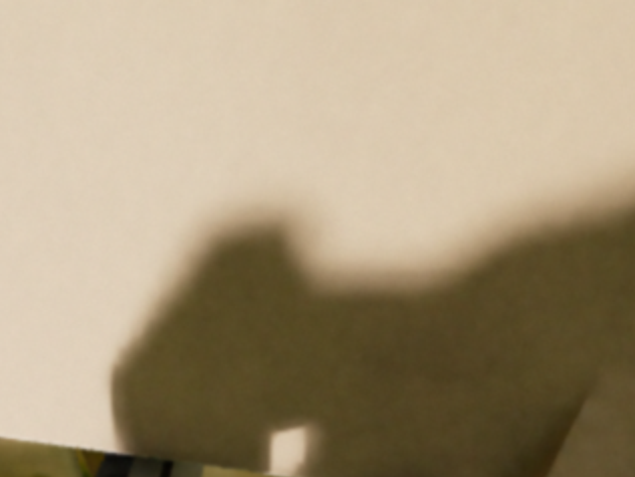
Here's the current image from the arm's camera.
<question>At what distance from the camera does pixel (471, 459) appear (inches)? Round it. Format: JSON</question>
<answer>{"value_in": 3}</answer>
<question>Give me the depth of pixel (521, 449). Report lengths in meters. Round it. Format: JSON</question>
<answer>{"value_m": 0.08}</answer>
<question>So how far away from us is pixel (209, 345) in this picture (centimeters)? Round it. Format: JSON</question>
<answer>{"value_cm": 8}</answer>
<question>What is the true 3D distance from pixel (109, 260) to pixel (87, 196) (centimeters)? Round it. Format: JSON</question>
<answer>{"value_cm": 1}</answer>
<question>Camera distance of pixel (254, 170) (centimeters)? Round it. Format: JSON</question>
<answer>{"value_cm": 7}</answer>
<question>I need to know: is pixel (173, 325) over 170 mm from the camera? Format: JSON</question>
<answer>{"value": false}</answer>
